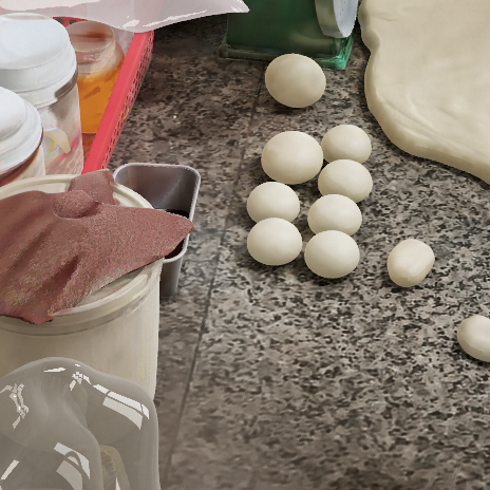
The dough ball at pixel x=296, y=85 lies at roughly 1.9 meters from the camera.
